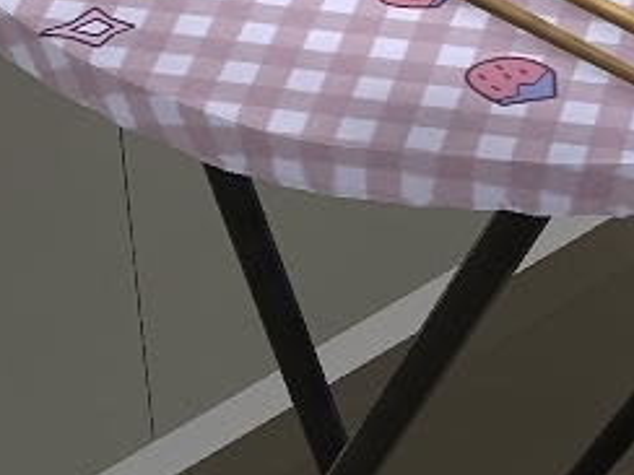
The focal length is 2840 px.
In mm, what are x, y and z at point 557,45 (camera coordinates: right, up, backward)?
(87, 69, -1023)

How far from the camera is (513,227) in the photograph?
1086mm

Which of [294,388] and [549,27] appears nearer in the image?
[549,27]

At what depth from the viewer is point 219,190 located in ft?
4.302

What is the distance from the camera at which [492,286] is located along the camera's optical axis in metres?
1.124

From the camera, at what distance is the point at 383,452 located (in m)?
1.259

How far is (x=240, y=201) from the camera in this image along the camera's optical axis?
1.311 meters

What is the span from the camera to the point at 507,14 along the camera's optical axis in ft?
3.394

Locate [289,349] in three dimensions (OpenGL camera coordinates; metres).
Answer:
(-0.013, -0.052, -1.332)

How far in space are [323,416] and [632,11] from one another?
1.216 ft

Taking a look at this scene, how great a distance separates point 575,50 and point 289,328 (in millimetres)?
347

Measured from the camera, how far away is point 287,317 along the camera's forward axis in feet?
4.355

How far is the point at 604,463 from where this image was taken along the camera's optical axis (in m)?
1.730

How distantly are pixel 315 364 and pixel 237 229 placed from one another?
76mm

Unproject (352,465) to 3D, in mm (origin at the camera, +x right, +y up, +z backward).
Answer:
(16, -103, -1278)

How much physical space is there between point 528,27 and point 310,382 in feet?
1.145

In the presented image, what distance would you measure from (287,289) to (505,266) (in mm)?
235

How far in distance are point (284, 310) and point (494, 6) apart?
0.322 m

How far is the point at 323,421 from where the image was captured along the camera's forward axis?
134.2cm
